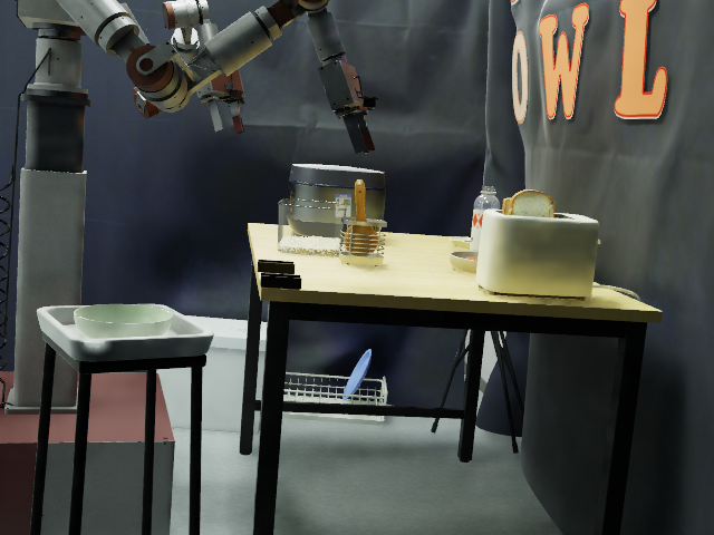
how far away is the spot at pixel (x=474, y=291) from the camera in this shot
Answer in metres.
Maybe 1.88 m.

how far away is the white container at (x=63, y=322) from the camera in this shot
Answer in metres.
Maybe 1.56 m.

how far away is the white toaster at (x=568, y=271) from the camera in this shot
Answer in metres.
Maybe 1.84 m.

how far away is the silver wire utensil holder at (x=346, y=259) from the camera in this shot
Answer in metres.
Maybe 2.10 m.

how far away is the spot at pixel (x=713, y=490) from the camera in this shot
Answer in metres.
Maybe 1.67 m.

how far away is the bread slice at (x=528, y=202) from the camera in this shot
Answer in metres.
Maybe 1.83 m.

What is the depth value of the spot at pixel (x=385, y=25) in metres?
Looks like 3.27 m.

Quick sanity check: the spot at pixel (x=288, y=105) more than 2 m out from the camera? Write 1 for yes and 0 for no.
1

